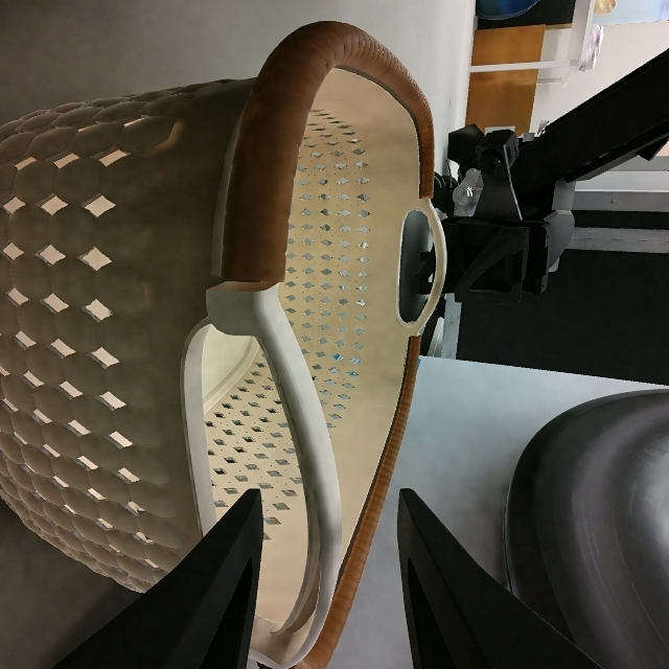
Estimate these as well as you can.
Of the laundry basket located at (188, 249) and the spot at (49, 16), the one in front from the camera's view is the laundry basket located at (188, 249).
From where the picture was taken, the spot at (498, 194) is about 387 millimetres away.
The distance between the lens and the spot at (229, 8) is 314 millimetres.
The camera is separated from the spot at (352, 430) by 323 millimetres.
